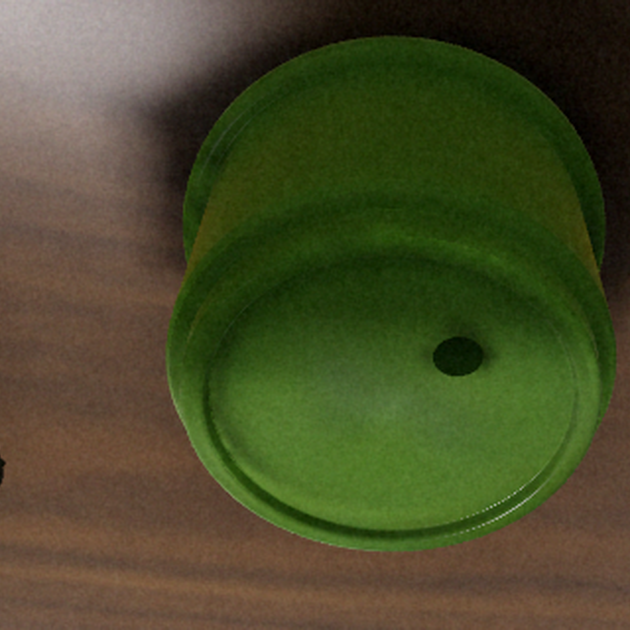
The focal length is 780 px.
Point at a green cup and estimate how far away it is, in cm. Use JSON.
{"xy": [463, 315], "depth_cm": 6.5}
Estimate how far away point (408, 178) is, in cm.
6.2
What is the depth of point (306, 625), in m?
0.14
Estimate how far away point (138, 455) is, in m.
0.12
